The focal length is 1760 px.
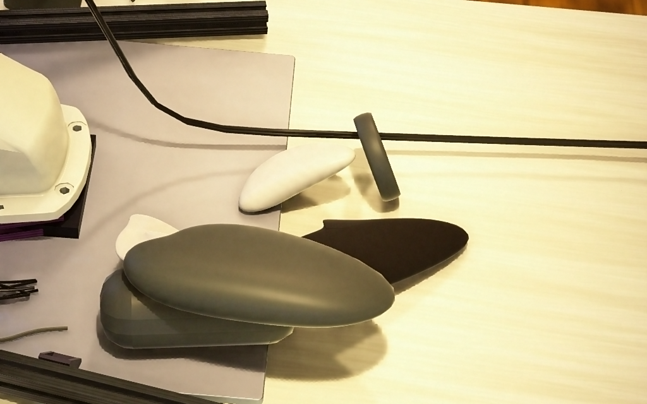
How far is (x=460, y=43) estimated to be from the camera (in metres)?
1.757

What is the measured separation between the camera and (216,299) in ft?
4.447

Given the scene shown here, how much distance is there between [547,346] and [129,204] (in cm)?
38.6

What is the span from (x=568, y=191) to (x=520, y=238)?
0.081m

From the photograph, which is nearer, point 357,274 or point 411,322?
point 357,274

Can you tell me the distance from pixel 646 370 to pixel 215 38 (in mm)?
554

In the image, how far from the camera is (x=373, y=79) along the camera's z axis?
1708mm

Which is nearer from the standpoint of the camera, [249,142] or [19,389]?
[19,389]

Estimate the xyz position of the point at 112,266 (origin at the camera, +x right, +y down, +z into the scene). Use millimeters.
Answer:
(-180, 55, 1494)

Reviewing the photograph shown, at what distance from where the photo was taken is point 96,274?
58.51 inches

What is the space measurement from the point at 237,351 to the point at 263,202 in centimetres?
16.2

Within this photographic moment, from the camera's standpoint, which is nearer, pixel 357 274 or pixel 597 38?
pixel 357 274

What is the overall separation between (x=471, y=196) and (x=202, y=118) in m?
0.261

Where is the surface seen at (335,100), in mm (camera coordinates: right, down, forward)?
(12, -97, 1681)

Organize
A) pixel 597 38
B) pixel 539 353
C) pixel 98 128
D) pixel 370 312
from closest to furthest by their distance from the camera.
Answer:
1. pixel 370 312
2. pixel 539 353
3. pixel 98 128
4. pixel 597 38

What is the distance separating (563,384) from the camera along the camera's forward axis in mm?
1445

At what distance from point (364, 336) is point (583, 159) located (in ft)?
1.029

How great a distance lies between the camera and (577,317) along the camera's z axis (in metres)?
1.500

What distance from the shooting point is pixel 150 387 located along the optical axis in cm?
137.1

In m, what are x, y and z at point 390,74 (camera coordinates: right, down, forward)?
(0.065, -0.124, 1.715)

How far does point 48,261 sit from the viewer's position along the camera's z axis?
58.81 inches

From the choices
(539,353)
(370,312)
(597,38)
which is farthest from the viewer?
(597,38)

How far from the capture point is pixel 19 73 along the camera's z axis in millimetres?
1491
